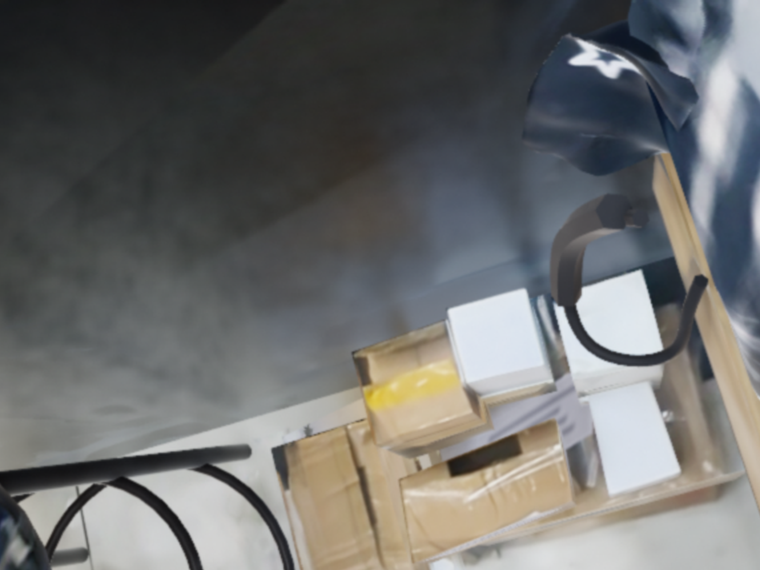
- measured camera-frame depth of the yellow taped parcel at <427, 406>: 120 cm
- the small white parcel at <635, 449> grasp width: 8 cm
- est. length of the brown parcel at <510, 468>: 19 cm
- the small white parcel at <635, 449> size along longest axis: 11 cm
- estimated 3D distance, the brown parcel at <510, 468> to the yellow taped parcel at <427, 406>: 12 cm
